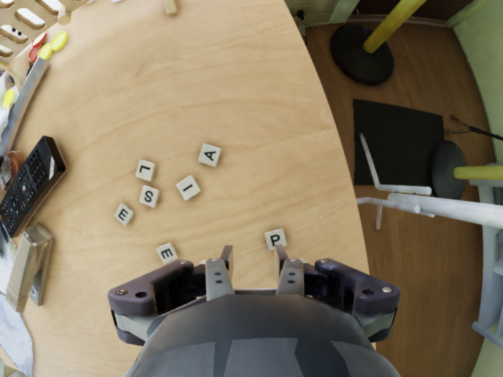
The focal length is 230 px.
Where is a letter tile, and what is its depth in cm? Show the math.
Position in the image: (207, 156)
Edge pixels: (206, 164), (212, 145)
Size in pixels = √((212 − 206)² + (164 − 145)²) = 20 px
True size ≈ 1.8 cm
Distance from the camera = focal length × true size ÷ size in pixels = 230 × 1.8 ÷ 20 = 20.7 cm
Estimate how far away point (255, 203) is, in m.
0.228
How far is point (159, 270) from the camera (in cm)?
11.7
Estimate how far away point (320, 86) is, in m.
0.223
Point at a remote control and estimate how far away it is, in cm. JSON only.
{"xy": [18, 208], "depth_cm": 19.9}
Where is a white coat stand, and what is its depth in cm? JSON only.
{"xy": [429, 209], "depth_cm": 40.7}
